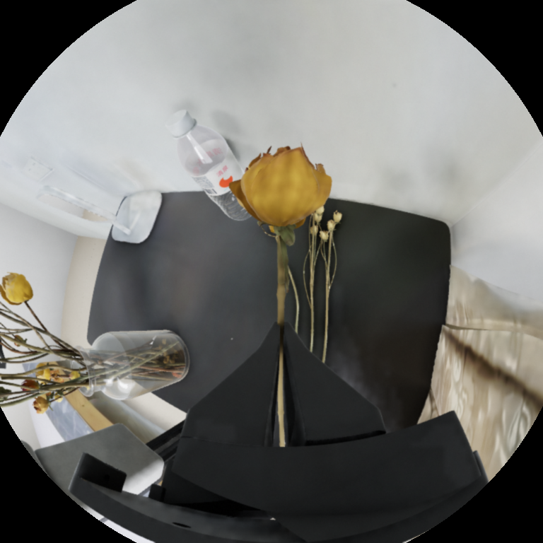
Q1. How far back from the lens is the white table mirror at (131, 228), in centimetres?
A1. 42.7 cm

Q2. Of the clear glass vase at (156, 351) and the dried flower stem at (75, 384), which has the smaller depth?
A2. the dried flower stem

Q3. Tell me if pixel (195, 334) is beyond 20 cm from the camera.
A3. yes

